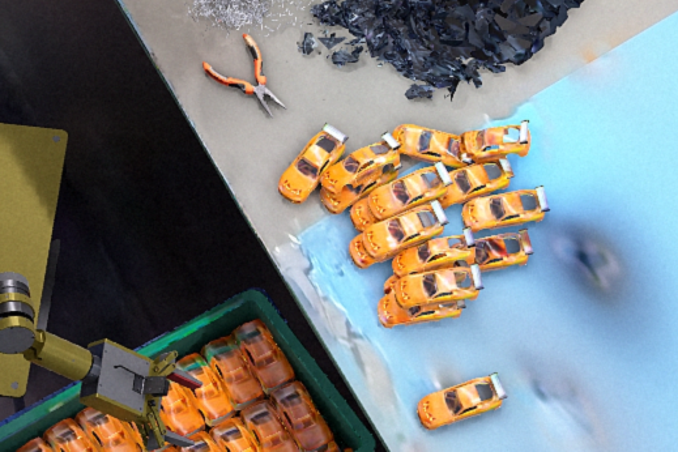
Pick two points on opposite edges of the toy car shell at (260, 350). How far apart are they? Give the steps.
Real span: about 12.4 cm
Endpoints: (244, 322), (282, 386)
Span in the image = sqrt((282 - 244)^2 + (386 - 322)^2) = 74 px
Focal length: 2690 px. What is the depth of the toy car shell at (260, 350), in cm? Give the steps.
Depth = focal length * real span / span in the image = 2690 * 12.4 / 74 = 450.8 cm
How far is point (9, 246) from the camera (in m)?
4.603
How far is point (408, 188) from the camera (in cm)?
420.1
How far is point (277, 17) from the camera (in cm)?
437.4
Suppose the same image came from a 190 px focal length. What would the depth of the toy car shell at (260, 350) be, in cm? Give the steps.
Depth = focal length * real span / span in the image = 190 * 12.4 / 74 = 31.8 cm
